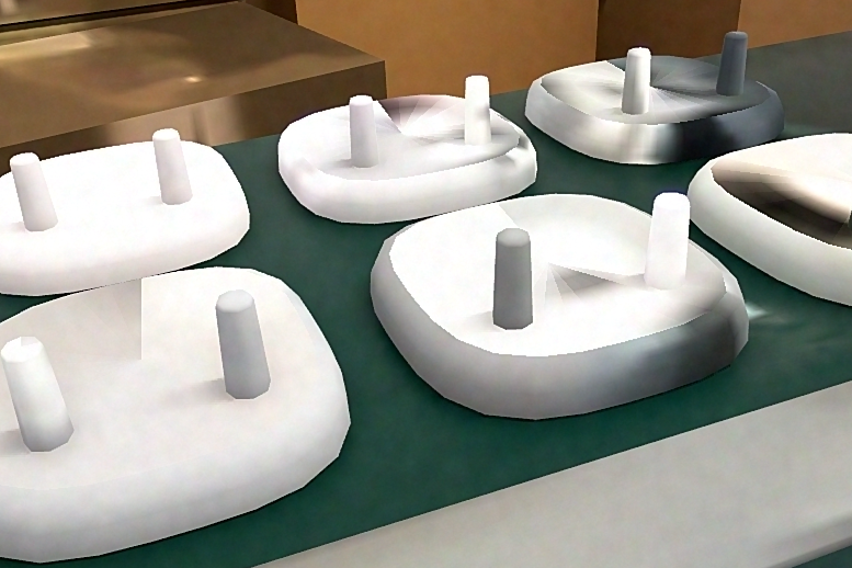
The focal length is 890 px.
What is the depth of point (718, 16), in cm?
129.6
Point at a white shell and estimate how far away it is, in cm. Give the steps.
Position in the image: (529, 322)
Opposite edges: (390, 337), (727, 270)
Span in pixels = sqrt((727 - 390)^2 + (337 - 270)^2) = 344 px
Physical span ≈ 10.6 cm
Depth = focal length * physical span / span in pixels = 890 * 10.6 / 344 = 27.4 cm
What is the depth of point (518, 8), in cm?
142.1
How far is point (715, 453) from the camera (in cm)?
22.5
